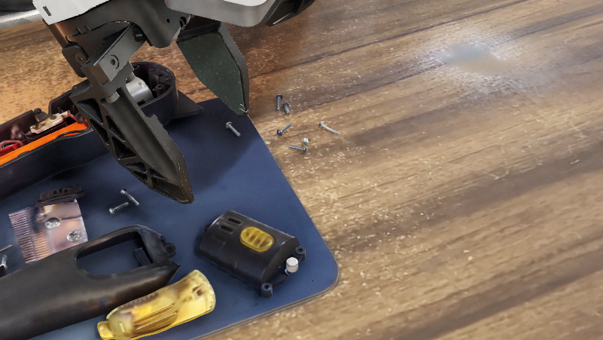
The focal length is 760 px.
Prompt: What's the distance to the black motor cover near (272, 255) from the camera position? A rough figure will do. Use a full sentence.
Response: In this image, the depth of the black motor cover near (272, 255) is roughly 39 cm.

Prompt: What distance is the black ridged block near (73, 192) from the camera at? A rough figure will do. Use a full sentence.
Response: The camera is separated from the black ridged block near (73, 192) by 44 cm.

Prompt: between the surface at (58, 10) and the surface at (290, 223) which is further from camera
Use a full sentence.
Response: As for the surface at (58, 10) and the surface at (290, 223), the farther away is the surface at (290, 223).

